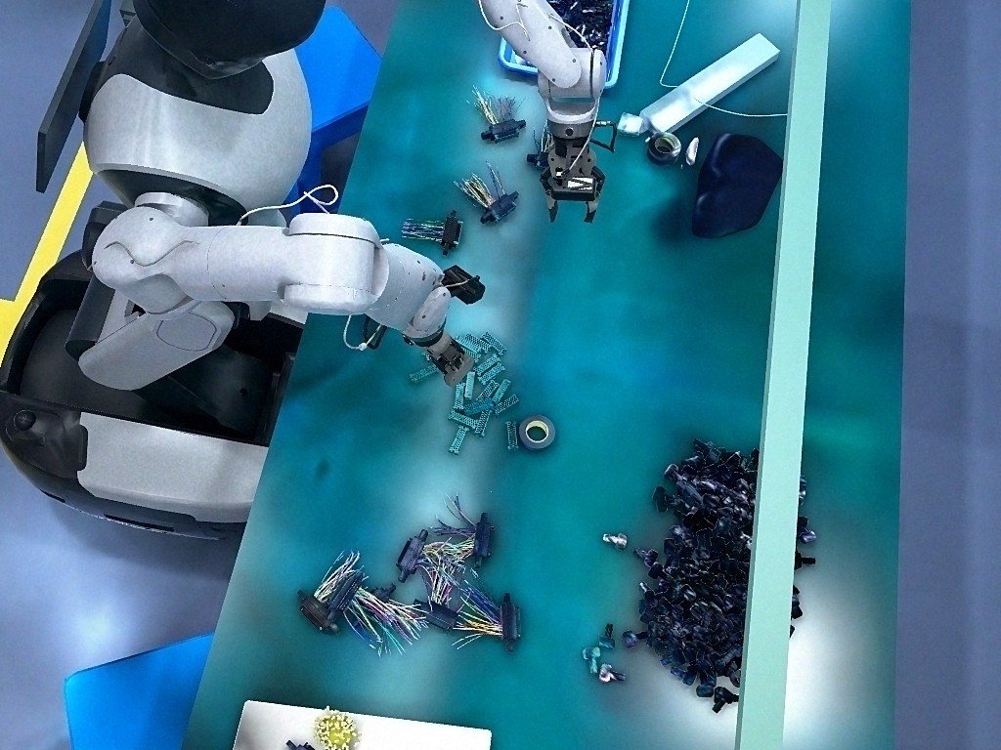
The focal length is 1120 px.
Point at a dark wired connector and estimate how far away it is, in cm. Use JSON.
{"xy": [347, 587], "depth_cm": 176.6}
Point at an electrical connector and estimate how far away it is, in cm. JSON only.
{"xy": [496, 212], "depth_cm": 211.0}
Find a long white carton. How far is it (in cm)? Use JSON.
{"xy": [706, 80], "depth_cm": 227.5}
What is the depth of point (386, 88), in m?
2.251
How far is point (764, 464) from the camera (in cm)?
112.5
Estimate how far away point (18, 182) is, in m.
2.943
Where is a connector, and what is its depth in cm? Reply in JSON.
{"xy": [413, 550], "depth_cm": 181.7}
